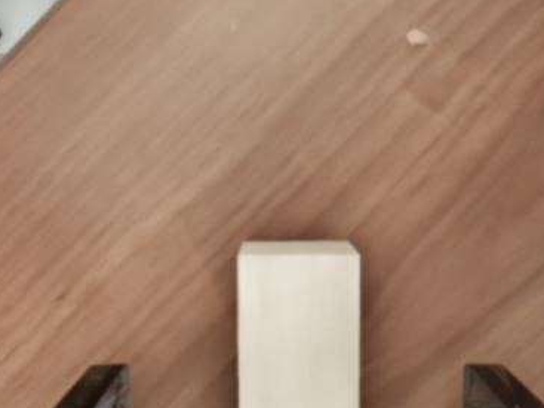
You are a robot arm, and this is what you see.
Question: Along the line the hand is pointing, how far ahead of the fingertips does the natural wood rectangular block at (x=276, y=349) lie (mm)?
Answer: The natural wood rectangular block at (x=276, y=349): 6 mm.

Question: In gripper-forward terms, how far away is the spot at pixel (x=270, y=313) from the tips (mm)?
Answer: Estimated 6 mm.

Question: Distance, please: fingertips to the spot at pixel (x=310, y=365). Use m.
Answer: It's 0.007 m.

